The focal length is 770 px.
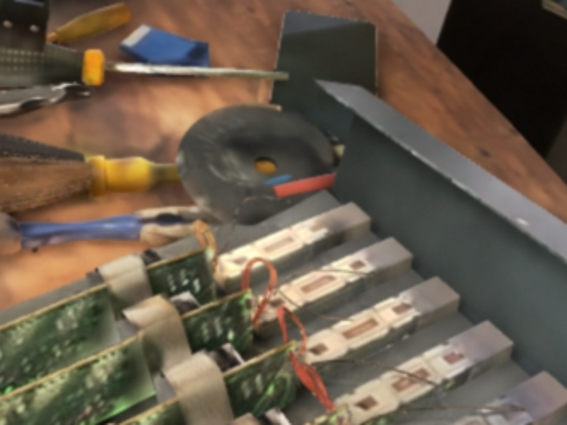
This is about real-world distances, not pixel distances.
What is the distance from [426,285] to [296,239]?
0.069 m

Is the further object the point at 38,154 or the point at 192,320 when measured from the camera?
the point at 38,154

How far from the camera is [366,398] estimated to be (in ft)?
1.045

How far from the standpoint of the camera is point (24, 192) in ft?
1.333

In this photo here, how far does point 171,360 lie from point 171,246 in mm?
109

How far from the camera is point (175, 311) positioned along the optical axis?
0.302 m

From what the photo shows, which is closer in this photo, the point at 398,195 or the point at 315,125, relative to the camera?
the point at 398,195

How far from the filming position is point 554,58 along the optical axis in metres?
0.651

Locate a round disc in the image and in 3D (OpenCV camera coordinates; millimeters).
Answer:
[289,145], at (3, -40, 464)

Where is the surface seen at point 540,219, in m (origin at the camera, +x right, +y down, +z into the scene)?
(0.104, 0.003, 0.319)

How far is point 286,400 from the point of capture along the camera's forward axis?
0.318 meters

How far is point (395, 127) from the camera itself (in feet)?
1.200

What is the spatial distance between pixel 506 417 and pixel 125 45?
356mm

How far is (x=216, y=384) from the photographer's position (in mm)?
280

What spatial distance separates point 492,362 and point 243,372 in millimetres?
117

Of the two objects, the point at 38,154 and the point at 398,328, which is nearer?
the point at 398,328

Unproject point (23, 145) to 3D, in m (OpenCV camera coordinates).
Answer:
(-0.151, -0.039, 0.437)

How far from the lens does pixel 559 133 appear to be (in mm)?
692
